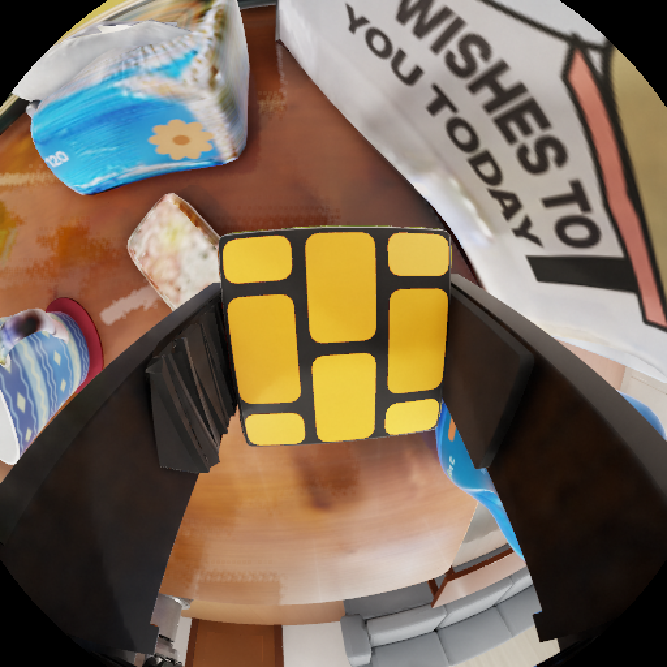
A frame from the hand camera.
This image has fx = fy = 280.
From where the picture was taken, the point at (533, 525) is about 2.8 cm away.
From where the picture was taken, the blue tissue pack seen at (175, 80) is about 7.1 cm away.
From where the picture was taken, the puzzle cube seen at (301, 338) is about 6.0 cm away.
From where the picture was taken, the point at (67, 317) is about 14.9 cm away.
